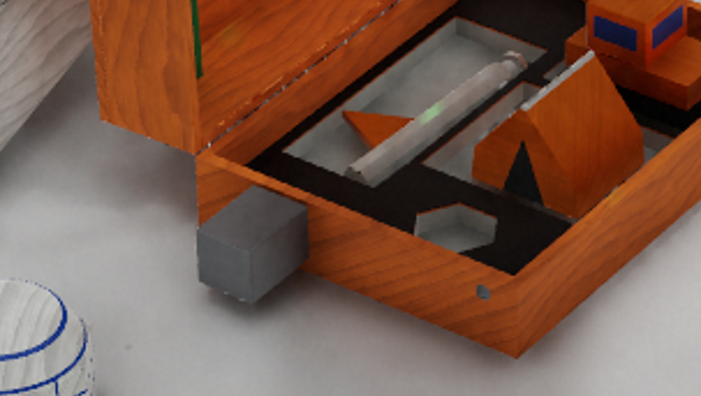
In this picture, how far from the camera is the tent at 577,144? Report lengths in centimeters. Around 107 centimetres.
what's the real distance the point at 292,288 to the tent at 577,144
Report lengths in centimeters. Close to 7 centimetres.
Give me the depth of the point at 281,246. Report lengths in centimeters. About 105 centimetres from the camera.
What's the camera's distance to the point at 517,128? Report lengths in centimeters. Maybe 107 centimetres.
